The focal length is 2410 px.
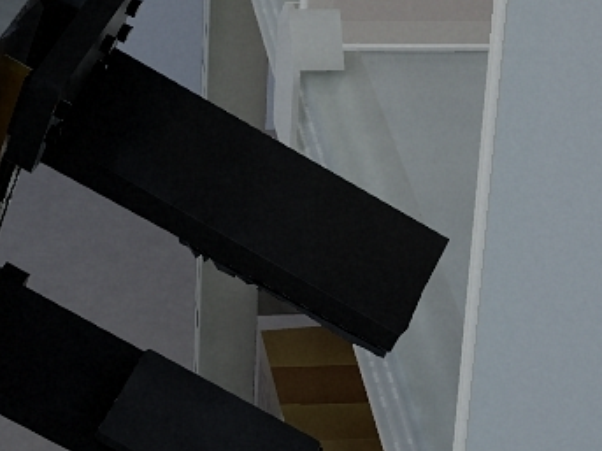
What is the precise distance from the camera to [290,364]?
1451 millimetres

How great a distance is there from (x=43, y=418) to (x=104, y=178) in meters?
0.084

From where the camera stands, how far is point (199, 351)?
5.171 ft

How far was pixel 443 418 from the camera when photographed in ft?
2.713

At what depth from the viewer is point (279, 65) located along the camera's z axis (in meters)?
1.136

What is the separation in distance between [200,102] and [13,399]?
0.297 ft

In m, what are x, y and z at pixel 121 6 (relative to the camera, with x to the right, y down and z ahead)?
(-0.035, -0.043, 0.473)

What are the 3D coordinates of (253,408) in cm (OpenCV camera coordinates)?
(-1.1, 4.2, 55.0)

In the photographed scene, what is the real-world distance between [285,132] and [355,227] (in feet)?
2.097

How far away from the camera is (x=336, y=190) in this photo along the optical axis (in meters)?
0.487

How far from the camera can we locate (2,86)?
46.2 cm

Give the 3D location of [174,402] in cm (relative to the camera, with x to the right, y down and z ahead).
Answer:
(-2.9, 4.0, 54.4)

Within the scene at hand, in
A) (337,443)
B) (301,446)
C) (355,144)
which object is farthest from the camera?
(337,443)

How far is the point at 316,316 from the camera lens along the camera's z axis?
0.476m

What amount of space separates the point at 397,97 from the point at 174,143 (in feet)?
1.968

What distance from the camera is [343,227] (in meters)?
0.482

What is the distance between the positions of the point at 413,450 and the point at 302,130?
0.960 ft

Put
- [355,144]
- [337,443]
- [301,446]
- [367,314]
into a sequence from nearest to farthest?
[367,314]
[301,446]
[355,144]
[337,443]

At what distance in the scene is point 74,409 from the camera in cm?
53.9

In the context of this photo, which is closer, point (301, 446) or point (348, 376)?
point (301, 446)

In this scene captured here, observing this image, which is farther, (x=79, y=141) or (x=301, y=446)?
(x=301, y=446)
